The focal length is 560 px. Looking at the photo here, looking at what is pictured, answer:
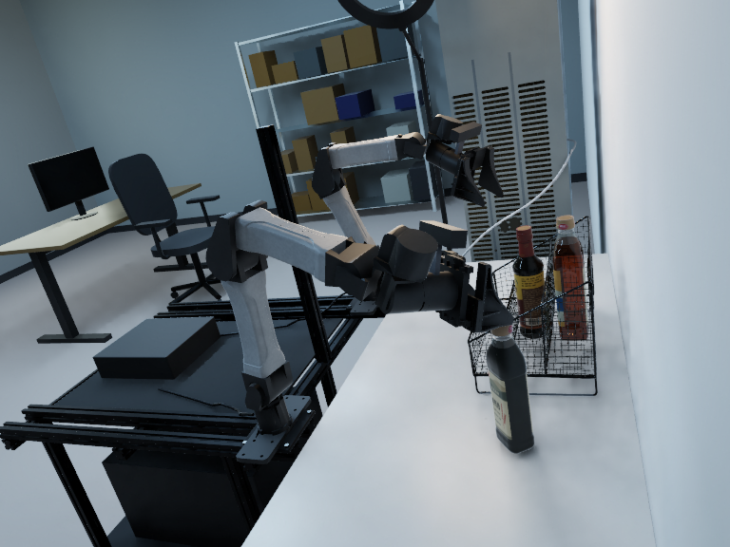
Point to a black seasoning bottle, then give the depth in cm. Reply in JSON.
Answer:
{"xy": [502, 356], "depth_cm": 88.3}

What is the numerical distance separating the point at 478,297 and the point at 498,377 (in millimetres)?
178

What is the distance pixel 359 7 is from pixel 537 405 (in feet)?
3.861

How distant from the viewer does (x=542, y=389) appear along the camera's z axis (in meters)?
1.096

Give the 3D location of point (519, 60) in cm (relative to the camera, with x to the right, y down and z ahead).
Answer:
(46.2, -63.8, 166.3)

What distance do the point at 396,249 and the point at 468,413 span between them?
18.93 inches

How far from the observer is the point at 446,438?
101.9 cm

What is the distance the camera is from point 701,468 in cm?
39.1

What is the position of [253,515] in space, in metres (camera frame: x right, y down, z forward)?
(-0.264, 0.571, 1.315)

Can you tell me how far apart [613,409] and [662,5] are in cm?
75.2

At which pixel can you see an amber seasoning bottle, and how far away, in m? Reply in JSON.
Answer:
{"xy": [568, 272], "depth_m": 1.104}

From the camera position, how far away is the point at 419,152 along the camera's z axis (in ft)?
4.549

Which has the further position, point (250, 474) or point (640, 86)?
point (250, 474)

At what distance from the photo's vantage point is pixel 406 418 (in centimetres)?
109.8

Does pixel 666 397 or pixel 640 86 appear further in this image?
pixel 640 86

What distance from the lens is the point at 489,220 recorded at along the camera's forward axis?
1.891 meters

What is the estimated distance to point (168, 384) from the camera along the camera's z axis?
1.456m

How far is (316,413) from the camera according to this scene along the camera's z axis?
5.563ft

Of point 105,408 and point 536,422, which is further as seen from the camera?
point 105,408
